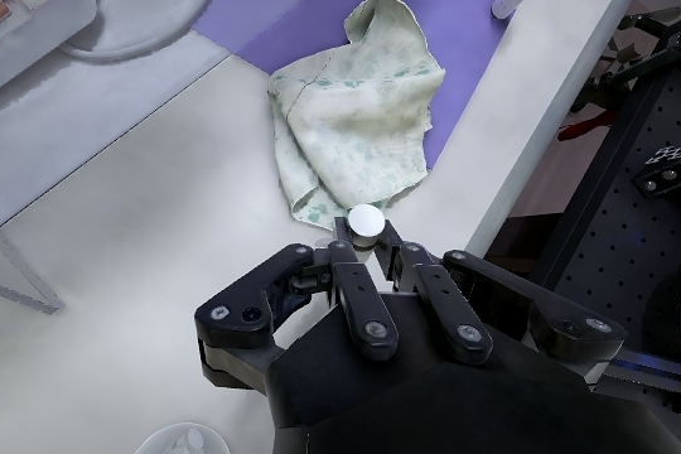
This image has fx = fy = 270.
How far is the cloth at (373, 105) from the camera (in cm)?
28.7
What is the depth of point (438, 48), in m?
0.333
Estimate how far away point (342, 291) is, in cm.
9.0
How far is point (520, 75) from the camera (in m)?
0.347
